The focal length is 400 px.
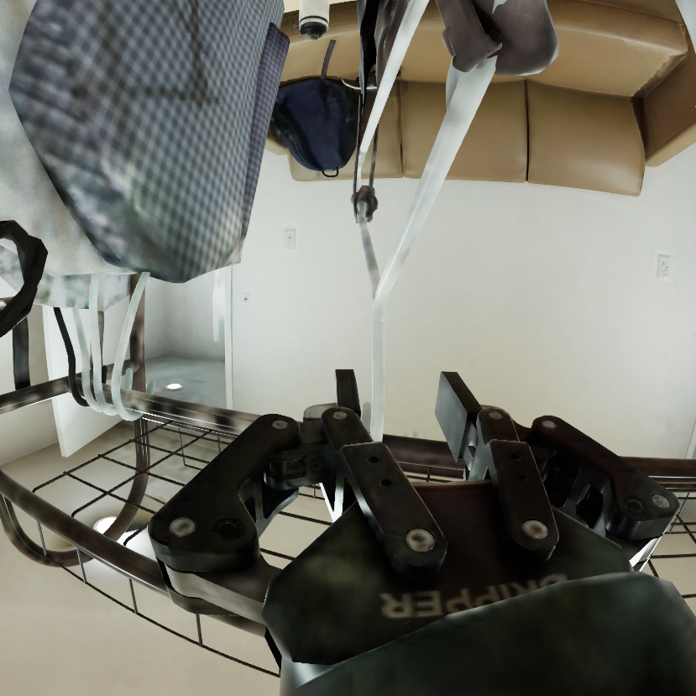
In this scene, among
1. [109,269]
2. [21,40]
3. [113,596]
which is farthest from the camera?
[113,596]

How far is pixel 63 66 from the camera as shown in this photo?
0.153 meters

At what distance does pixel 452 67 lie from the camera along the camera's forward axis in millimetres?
86

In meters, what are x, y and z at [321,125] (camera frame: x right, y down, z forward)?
(-0.098, -0.956, 1.523)

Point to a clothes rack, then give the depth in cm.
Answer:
(69, 527), 19.4 cm

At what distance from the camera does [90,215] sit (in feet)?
0.700

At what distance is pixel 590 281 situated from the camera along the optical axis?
1702 millimetres

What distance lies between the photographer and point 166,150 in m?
0.285

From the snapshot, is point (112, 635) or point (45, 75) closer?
point (45, 75)

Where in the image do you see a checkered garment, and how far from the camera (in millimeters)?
[165,196], 296 millimeters

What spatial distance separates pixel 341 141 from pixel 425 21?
2.253 feet

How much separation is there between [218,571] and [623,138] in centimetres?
202.8

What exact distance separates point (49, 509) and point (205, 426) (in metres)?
0.135

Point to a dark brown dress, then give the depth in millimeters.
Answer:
(466, 28), 58 millimeters

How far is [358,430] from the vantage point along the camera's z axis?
11.3 cm

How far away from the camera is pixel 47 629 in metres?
0.877

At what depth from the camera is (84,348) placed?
287 millimetres

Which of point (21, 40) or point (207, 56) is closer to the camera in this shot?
point (21, 40)

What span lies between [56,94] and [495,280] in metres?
1.932

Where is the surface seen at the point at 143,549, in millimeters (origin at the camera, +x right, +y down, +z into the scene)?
(-915, 922, 1473)
